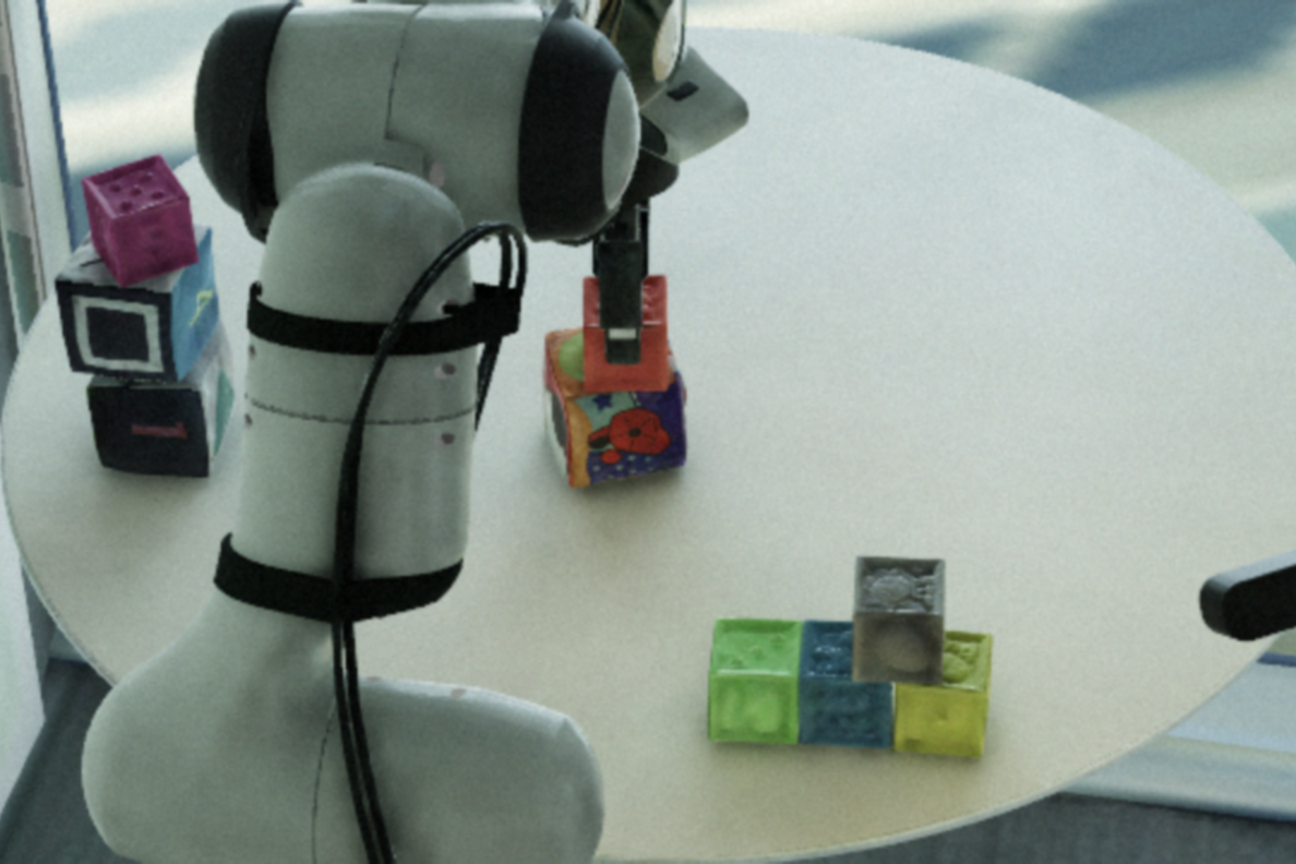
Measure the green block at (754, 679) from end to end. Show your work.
Physical span: about 7.4 cm
Edge pixels: (752, 741), (757, 619)
Span in the image = sqrt((757 - 752)^2 + (741 - 619)^2) = 122 px
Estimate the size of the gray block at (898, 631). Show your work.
Physical span: about 7.6 cm
Edge pixels: (898, 556), (898, 684)
Span in the image = 684 - 556 = 128 px
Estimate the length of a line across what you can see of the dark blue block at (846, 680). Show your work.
Physical span: about 7.5 cm
Edge pixels: (846, 622), (846, 746)
Span in the image = 746 - 622 = 124 px
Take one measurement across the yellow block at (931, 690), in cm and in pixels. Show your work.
Physical span: about 5.6 cm
Edge pixels: (895, 687), (988, 696)
Span in the image = sqrt((988 - 895)^2 + (696 - 687)^2) = 93 px
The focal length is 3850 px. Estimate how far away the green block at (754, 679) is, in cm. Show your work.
Distance = focal length * physical span / span in the image = 3850 * 7.4 / 122 = 233.5 cm
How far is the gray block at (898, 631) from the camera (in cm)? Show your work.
Distance = focal length * physical span / span in the image = 3850 * 7.6 / 128 = 228.6 cm
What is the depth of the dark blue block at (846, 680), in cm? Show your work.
Distance = focal length * physical span / span in the image = 3850 * 7.5 / 124 = 232.9 cm
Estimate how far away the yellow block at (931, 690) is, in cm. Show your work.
Distance = focal length * physical span / span in the image = 3850 * 5.6 / 93 = 231.8 cm
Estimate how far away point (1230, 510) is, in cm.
250.7
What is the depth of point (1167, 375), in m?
2.621
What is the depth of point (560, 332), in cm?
255.2
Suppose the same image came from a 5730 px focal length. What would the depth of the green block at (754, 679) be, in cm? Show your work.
Distance = focal length * physical span / span in the image = 5730 * 7.4 / 122 = 347.6 cm
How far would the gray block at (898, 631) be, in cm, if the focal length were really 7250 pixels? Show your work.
Distance = focal length * physical span / span in the image = 7250 * 7.6 / 128 = 430.5 cm
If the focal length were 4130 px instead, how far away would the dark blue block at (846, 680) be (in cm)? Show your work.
Distance = focal length * physical span / span in the image = 4130 * 7.5 / 124 = 249.8 cm
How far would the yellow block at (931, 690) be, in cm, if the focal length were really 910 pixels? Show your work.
Distance = focal length * physical span / span in the image = 910 * 5.6 / 93 = 54.8 cm
